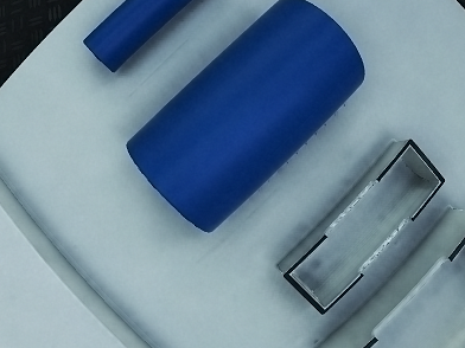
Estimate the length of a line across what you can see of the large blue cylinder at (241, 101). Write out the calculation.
Actual size ≈ 3.0 cm
Endpoints: (207, 65), (292, 155)
Size in pixels = √((292 − 207)² + (155 − 65)²) = 124 px
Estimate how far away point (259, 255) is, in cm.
10.8
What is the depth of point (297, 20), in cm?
8.2
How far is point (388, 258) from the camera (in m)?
0.10
